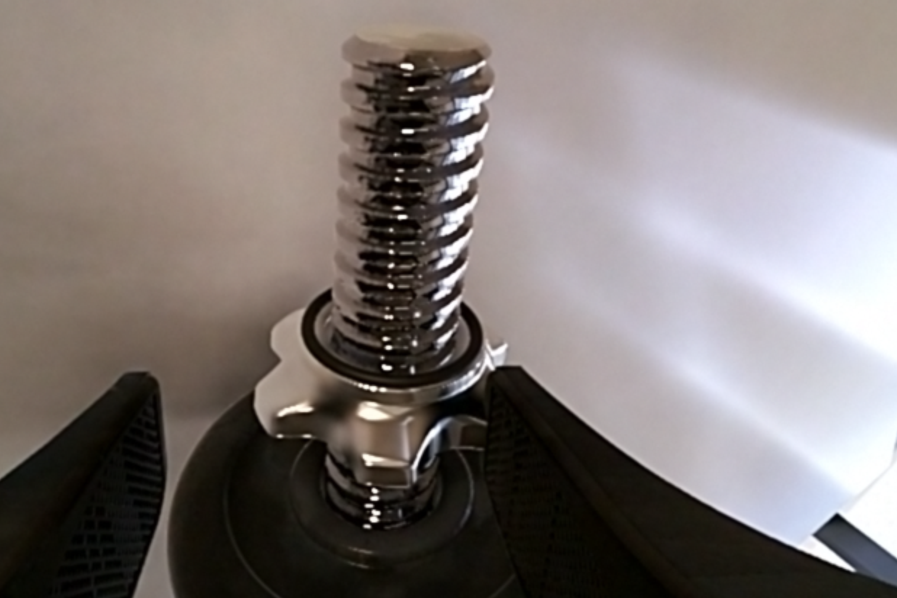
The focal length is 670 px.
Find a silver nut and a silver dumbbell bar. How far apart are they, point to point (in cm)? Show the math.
Silver nut: at (305, 383), depth ~ 12.2 cm
Silver dumbbell bar: at (408, 138), depth ~ 9.9 cm
Difference in the image plane ~ 4.4 cm
Depth difference = 12.2 - 9.9 = 2.3 cm
Straight-line distance = sqrt(difference in the image plane**2 + depth difference**2) = sqrt(4.4**2 + 2.3**2) = 5.0 cm
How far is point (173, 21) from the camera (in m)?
0.130
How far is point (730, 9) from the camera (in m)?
0.201
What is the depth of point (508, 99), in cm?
17.7
